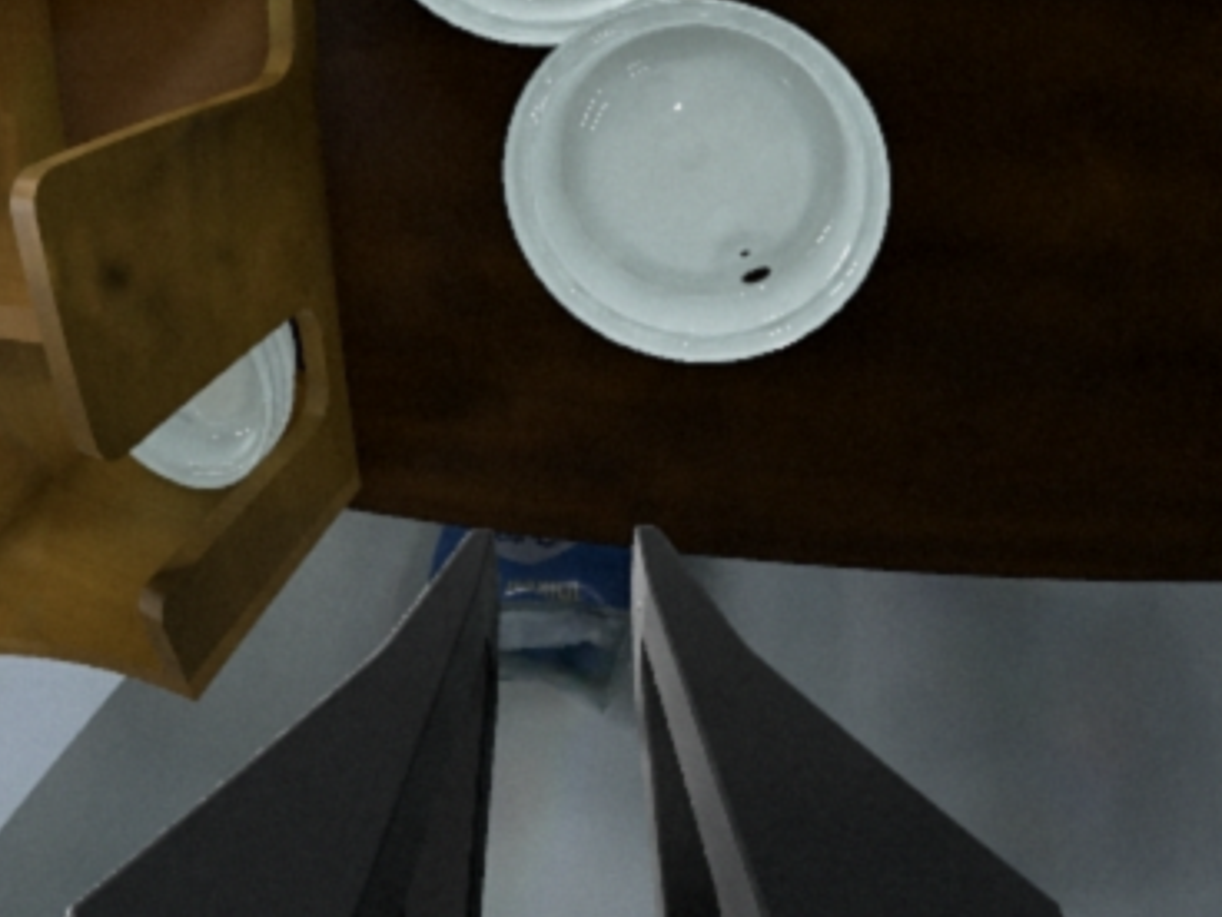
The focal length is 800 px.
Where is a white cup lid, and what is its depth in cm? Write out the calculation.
Position in the image: (632, 247)
Opposite edges: (504, 179), (889, 179)
Size in the image = 889 - 504 = 385 px
Real size ≈ 9.3 cm
Depth = focal length × real size / size in the image = 800 × 9.3 / 385 = 19.3 cm
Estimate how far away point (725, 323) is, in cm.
20.3
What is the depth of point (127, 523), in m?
0.244
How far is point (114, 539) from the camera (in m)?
0.236
